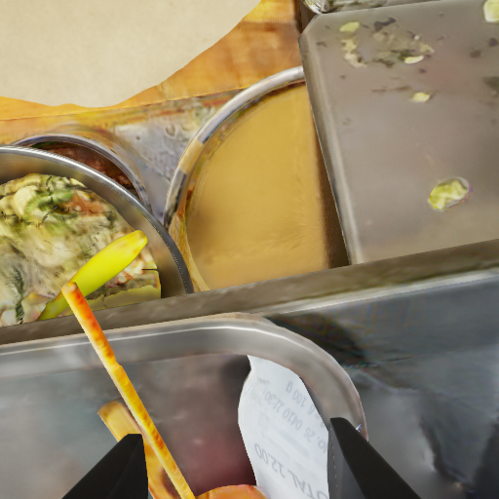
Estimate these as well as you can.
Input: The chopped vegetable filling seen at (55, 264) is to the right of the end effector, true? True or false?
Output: False.
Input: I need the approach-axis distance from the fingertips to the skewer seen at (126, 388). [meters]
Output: 0.050 m.
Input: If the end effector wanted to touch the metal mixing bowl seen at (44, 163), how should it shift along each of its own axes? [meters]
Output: Left by 0.160 m, down by 0.054 m and forward by 0.372 m.
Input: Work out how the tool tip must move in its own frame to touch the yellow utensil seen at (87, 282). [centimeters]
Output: Left by 13.7 cm, down by 15.8 cm and forward by 36.6 cm.
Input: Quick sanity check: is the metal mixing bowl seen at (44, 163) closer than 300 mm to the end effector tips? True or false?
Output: False.
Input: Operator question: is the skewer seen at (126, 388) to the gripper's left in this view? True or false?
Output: True.
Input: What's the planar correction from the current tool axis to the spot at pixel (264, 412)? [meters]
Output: Right by 0.008 m and down by 0.054 m.
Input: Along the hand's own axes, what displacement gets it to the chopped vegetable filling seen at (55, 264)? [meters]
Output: Left by 0.169 m, down by 0.151 m and forward by 0.386 m.
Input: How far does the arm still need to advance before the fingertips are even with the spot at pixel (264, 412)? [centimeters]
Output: 7.5 cm.
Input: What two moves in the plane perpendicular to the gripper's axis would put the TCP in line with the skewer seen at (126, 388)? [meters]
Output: Left by 0.032 m and down by 0.024 m.
